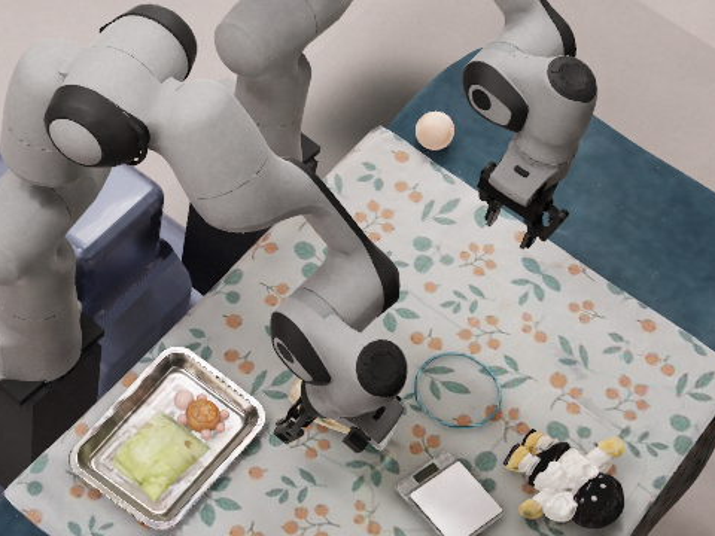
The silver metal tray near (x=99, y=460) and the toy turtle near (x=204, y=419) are 0.16m apart.
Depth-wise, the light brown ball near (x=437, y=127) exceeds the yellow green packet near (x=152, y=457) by 0.38m.
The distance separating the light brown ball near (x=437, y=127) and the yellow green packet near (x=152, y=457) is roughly 0.75m.
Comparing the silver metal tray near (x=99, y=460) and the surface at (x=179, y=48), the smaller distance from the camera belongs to the surface at (x=179, y=48).
